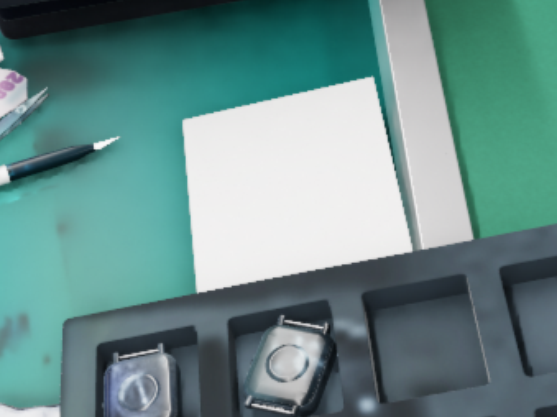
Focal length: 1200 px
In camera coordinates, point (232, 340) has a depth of 61.8 centimetres.
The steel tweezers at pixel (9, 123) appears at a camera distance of 76.6 centimetres.
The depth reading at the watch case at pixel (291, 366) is 59.3 centimetres.
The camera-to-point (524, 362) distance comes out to 58.3 centimetres.
